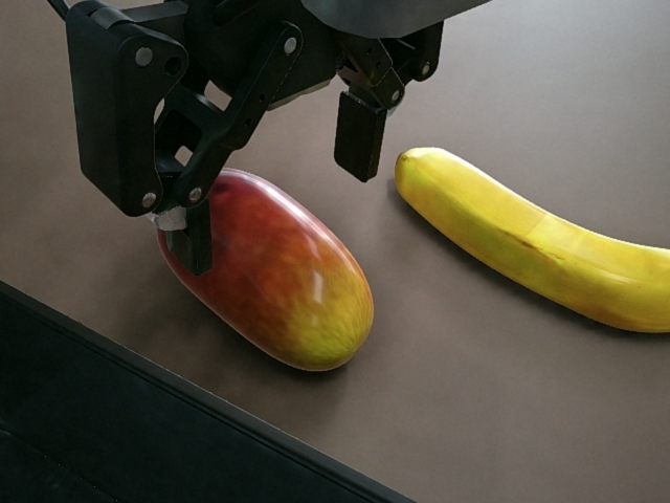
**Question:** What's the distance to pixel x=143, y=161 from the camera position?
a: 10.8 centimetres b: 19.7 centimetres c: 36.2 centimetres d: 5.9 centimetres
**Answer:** b: 19.7 centimetres

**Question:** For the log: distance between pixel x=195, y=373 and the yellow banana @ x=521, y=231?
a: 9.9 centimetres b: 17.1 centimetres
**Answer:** b: 17.1 centimetres

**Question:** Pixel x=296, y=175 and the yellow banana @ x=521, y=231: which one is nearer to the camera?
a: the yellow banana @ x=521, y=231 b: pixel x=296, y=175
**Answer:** a: the yellow banana @ x=521, y=231

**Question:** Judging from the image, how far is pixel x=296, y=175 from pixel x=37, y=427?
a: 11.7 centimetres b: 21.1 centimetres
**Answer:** b: 21.1 centimetres

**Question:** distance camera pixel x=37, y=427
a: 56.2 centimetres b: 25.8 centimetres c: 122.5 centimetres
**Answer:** b: 25.8 centimetres

